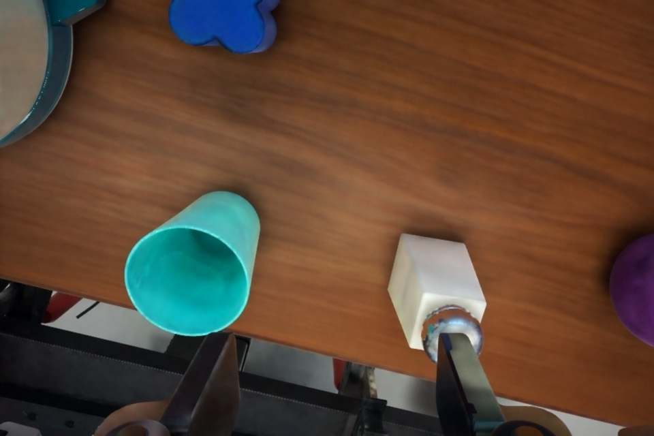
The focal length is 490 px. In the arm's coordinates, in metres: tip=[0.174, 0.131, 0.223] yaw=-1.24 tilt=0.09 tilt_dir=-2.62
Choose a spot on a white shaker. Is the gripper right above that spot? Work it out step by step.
White shaker: at (425, 308)
Going straight down, the gripper lands at: (338, 206)
Offset right in the picture: about 0.037 m
Offset up in the picture: about -0.027 m
Picture right, in the arm's axes = (cos(yaw), sin(yaw)) = (cos(-1.24), sin(-1.24)) = (0.325, -0.946)
Picture up, in the arm's axes = (-sin(yaw), cos(yaw)) = (0.946, 0.325)
Move = offset right * picture right + offset up * picture up = 0.037 * (0.325, -0.946) + (-0.027) * (0.946, 0.325) = (-0.014, -0.044) m
New position = tip + move = (0.174, 0.131) + (-0.014, -0.044) = (0.160, 0.087) m
Length of the move = sqrt((-0.014)^2 + (-0.044)^2) = 0.046 m
Lined up (within 0.02 m)? 0.046 >= 0.02, so no
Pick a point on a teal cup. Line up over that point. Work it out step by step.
Teal cup: at (219, 228)
Going straight down, the gripper lands at: (338, 206)
Offset right in the picture: about -0.047 m
Offset up in the picture: about 0.012 m (measured in the arm's xy plane; from this camera angle, the point appears below the landing spot)
Picture right, in the arm's axes = (cos(yaw), sin(yaw)) = (cos(-1.24), sin(-1.24)) = (0.325, -0.946)
Picture up, in the arm's axes = (-sin(yaw), cos(yaw)) = (0.946, 0.325)
Move = offset right * picture right + offset up * picture up = -0.047 * (0.325, -0.946) + 0.012 * (0.946, 0.325) = (-0.004, 0.048) m
New position = tip + move = (0.174, 0.131) + (-0.004, 0.048) = (0.170, 0.179) m
Length of the move = sqrt((-0.004)^2 + 0.048^2) = 0.048 m
Already lined up (within 0.02 m)? 0.048 >= 0.02, so no
